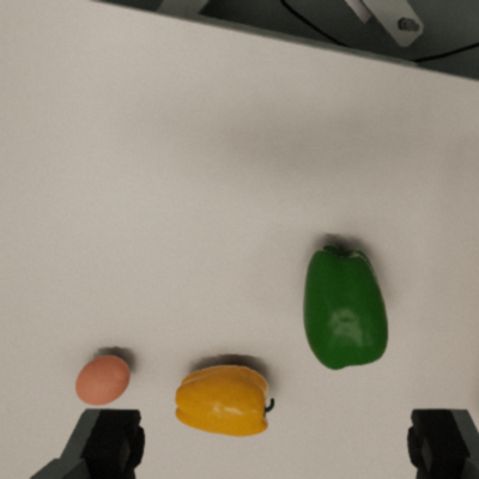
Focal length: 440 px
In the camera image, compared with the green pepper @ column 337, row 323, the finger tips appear lower.
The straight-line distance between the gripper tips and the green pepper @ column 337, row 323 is 10.2 inches.
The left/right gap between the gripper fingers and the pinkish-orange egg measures 7.5 inches to the left.
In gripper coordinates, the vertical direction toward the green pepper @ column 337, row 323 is down.
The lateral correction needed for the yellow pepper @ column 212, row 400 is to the left.
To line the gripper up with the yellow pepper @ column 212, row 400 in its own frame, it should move 2.7 inches to the left and 9.9 inches down.
